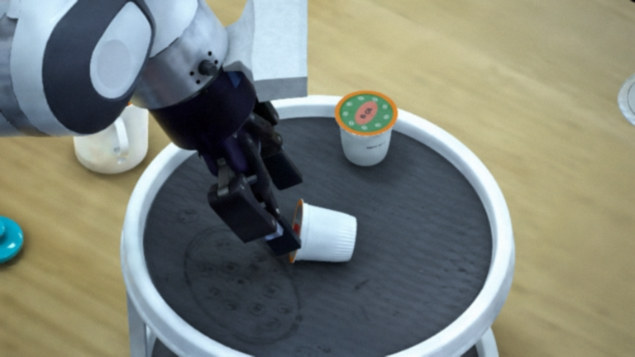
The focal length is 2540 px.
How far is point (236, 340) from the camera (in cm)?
191.1
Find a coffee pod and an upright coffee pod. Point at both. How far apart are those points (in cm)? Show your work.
Coffee pod: pixel (309, 221), depth ≈ 194.3 cm
Upright coffee pod: pixel (377, 117), depth ≈ 201.9 cm
Gap across the image ≈ 9.7 cm
Depth gap = 201.9 - 194.3 = 7.6 cm
Distance = √(gap across the image² + depth gap²) = √(9.7² + 7.6²) = 12.3 cm
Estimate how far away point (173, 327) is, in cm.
190.5
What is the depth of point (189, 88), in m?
1.802
